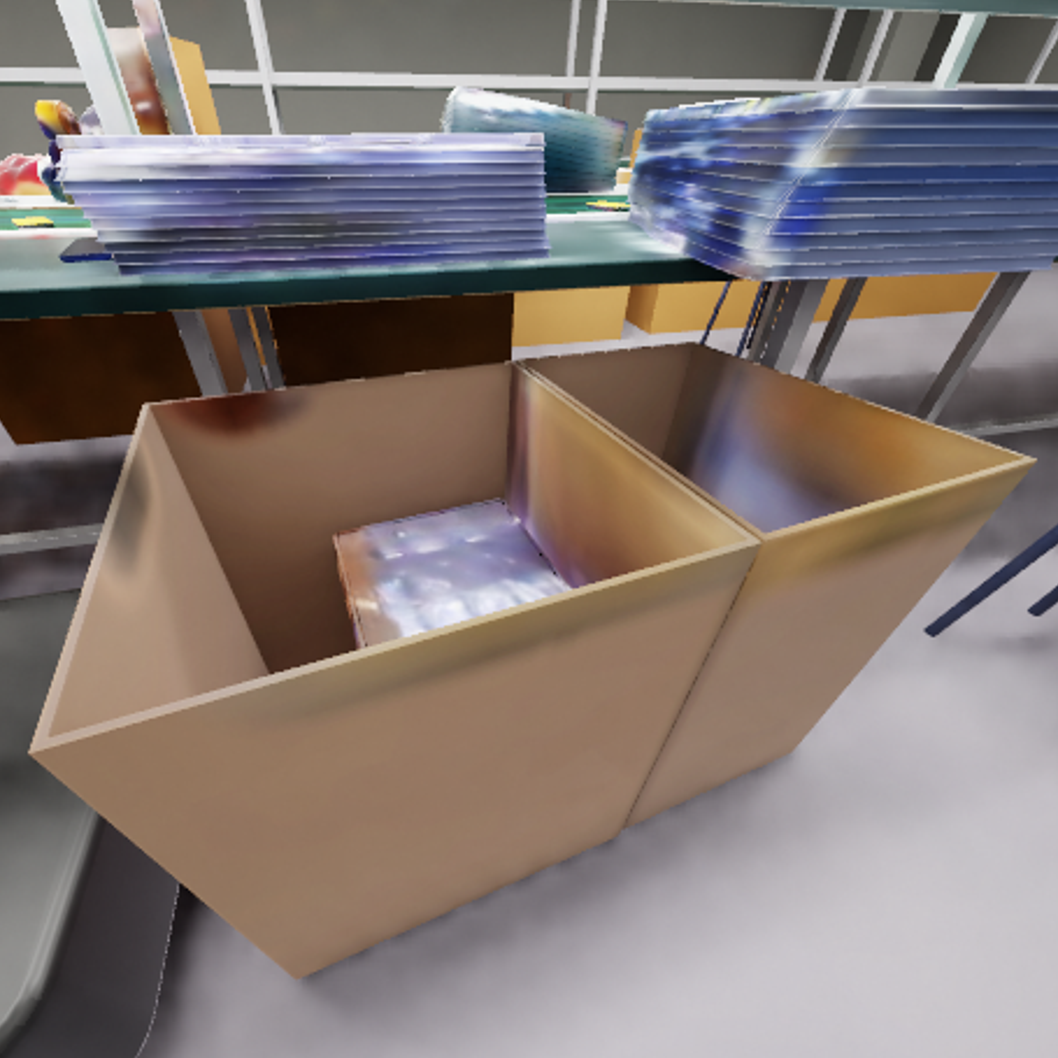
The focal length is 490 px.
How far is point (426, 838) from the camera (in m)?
0.531
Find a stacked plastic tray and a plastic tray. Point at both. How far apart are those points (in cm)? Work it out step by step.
Stacked plastic tray: pixel (143, 184), depth: about 53.2 cm
Plastic tray: pixel (347, 140), depth: about 54.1 cm
Difference in the image plane: about 22.6 cm
Depth difference = 54.1 - 53.2 = 0.9 cm
Distance = sqrt(difference in the image plane^2 + depth difference^2) = sqrt(22.6^2 + 0.9^2) = 22.6 cm
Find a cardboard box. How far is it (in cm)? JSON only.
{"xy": [787, 456], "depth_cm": 73.9}
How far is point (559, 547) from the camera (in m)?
0.732
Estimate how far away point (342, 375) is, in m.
1.924
